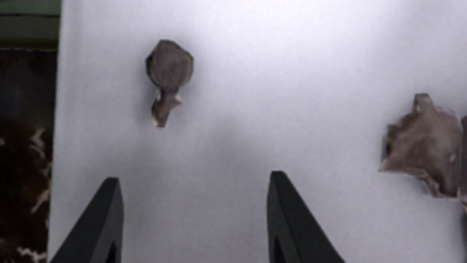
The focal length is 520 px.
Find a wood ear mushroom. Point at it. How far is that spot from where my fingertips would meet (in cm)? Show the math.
Where the fingertips would meet: at (194, 189), depth ≈ 13.1 cm
Wood ear mushroom: at (174, 60), depth ≈ 16.7 cm
Ahead = object depth − fingertip depth = 16.7 − 13.1 = 3.6 cm
Right of the fingertips ≈ -0.7 cm
Down from the fingertips ≈ -3.7 cm
Distance = √(ahead² + right² + down²) = √(3.6² + (-0.7)² + (-3.7)²) = 5.2 cm
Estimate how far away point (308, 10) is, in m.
0.169
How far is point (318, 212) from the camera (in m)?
0.192
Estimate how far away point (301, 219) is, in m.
0.105
